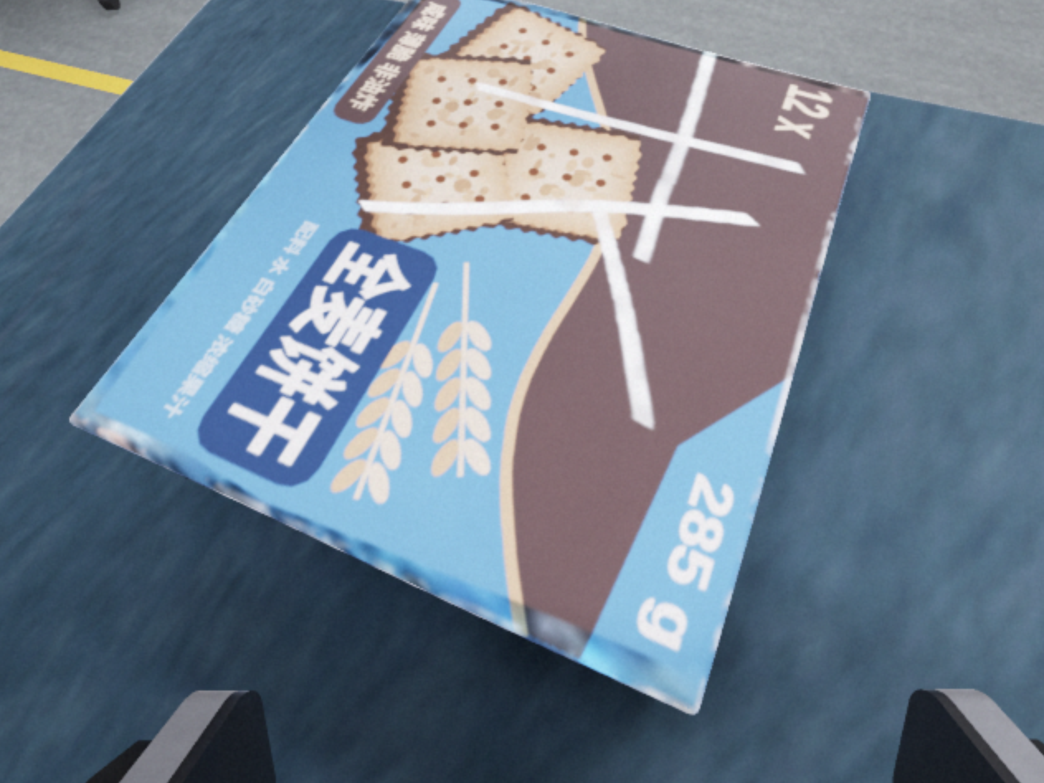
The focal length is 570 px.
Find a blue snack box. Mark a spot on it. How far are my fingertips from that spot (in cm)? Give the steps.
Where the fingertips would meet: at (583, 705), depth ≈ 8.2 cm
Blue snack box: at (407, 360), depth ≈ 12.6 cm
Ahead = object depth - fingertip depth = 12.6 - 8.2 = 4.4 cm
Right of the fingertips ≈ -3.7 cm
Down from the fingertips ≈ -5.2 cm
Total distance = √(ahead² + right² + down²) = √(4.4² + (-3.7)² + (-5.2)²) = 7.8 cm
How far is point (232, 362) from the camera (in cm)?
12.6
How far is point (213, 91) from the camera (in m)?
0.238
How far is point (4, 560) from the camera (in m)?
0.159
